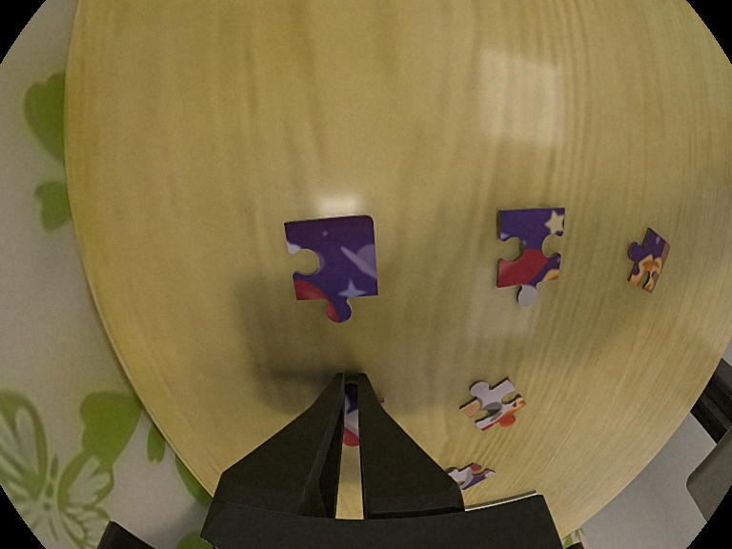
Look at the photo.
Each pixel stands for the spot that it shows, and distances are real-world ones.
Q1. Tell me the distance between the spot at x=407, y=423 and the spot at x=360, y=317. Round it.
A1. Roughly 7 cm.

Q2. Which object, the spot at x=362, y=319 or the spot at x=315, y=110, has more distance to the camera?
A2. The spot at x=362, y=319.

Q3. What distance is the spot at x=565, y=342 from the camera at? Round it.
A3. Roughly 12 cm.

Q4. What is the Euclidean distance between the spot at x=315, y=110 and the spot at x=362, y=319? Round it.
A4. Roughly 8 cm.

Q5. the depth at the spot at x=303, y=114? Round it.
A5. Roughly 8 cm.

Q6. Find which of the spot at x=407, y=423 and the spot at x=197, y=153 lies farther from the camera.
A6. The spot at x=407, y=423.

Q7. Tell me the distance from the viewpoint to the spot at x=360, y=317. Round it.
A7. Roughly 11 cm.

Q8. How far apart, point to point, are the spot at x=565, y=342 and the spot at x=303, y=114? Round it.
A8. Roughly 15 cm.

